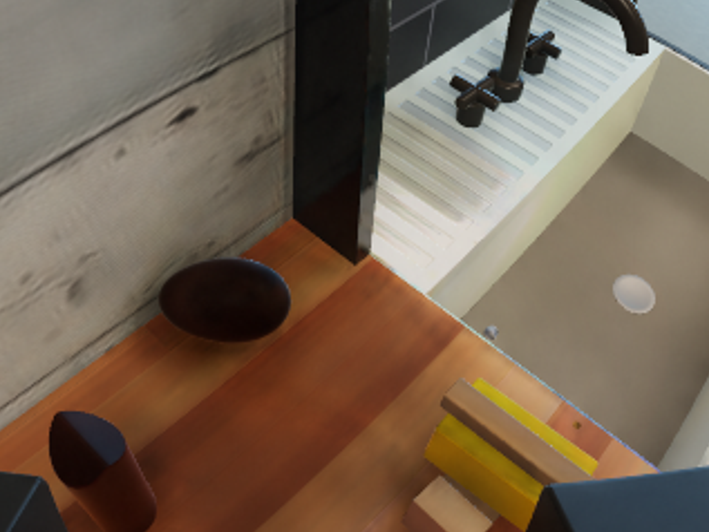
I'm curious how wide the dark brown egg at 244,300 is. (in metres) Leave out the unit. 0.038
Which of the dark brown egg at 244,300 and the small beige wooden block at 461,528 is at the front, depth-wise? small beige wooden block
Can you tell how far the wooden bar at 526,457 is from the camera? (in metres) Leave out the unit. 0.224
Give me the depth of the yellow block at 443,450. (in metres) Leave out the unit. 0.247
Guess how far the dark red cylinder at 124,499 is from the lens. (in metres) Leave out the unit. 0.222
Straight-line distance, the wooden bar at 526,457 to the dark brown egg at 244,300? (in metres) Leave out the unit. 0.132
